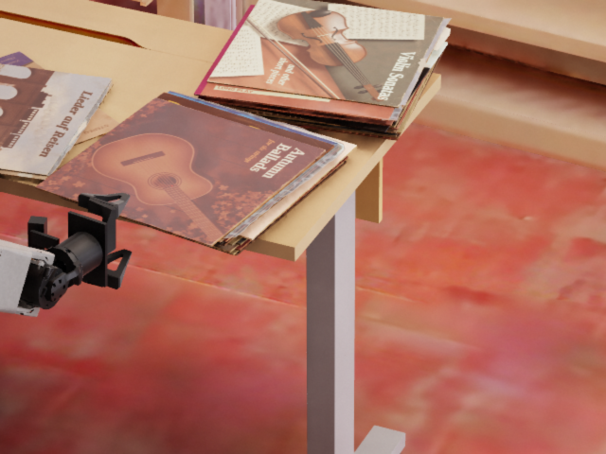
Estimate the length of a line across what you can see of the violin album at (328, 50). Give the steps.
Actual size ~ 31.8 cm
Edge pixels: (233, 38), (425, 63)
Size in the image = sqrt((425 - 233)**2 + (63 - 38)**2) = 194 px
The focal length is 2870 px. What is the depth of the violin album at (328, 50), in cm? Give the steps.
Depth = focal length * actual size / size in the image = 2870 * 31.8 / 194 = 470.4 cm
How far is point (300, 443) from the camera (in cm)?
507.5
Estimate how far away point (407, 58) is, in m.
4.585
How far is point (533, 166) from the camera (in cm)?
589.4
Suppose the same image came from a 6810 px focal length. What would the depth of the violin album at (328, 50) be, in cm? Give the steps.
Depth = focal length * actual size / size in the image = 6810 * 31.8 / 194 = 1116.3 cm
